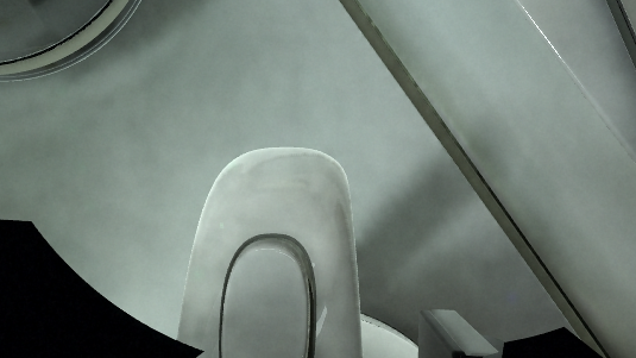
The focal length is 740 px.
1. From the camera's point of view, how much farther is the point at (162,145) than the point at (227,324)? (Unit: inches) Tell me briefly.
Depth-wise, the point at (162,145) exceeds the point at (227,324) by 9.4 inches.
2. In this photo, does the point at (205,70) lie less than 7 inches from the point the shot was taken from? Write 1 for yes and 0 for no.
0
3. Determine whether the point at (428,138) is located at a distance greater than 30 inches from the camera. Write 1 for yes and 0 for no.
0
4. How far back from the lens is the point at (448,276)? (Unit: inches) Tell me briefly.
The distance from the camera to the point at (448,276) is 14.1 inches.
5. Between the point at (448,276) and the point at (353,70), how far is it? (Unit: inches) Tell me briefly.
The estimated distance from the point at (448,276) to the point at (353,70) is 4.4 inches.
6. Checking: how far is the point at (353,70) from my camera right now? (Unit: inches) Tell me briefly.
The distance from the camera to the point at (353,70) is 14.6 inches.
